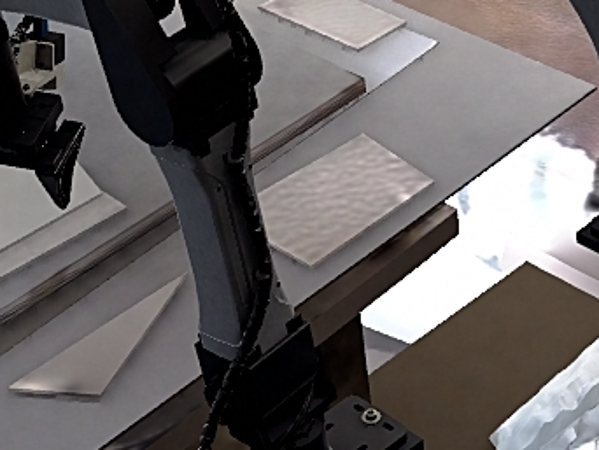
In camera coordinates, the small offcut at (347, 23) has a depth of 7.3 feet.
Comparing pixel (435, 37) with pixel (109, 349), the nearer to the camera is pixel (109, 349).
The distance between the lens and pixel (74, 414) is 5.9 feet.
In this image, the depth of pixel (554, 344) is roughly 8.1 feet.
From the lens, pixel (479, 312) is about 8.3 feet away.
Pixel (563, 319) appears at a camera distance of 8.2 feet.
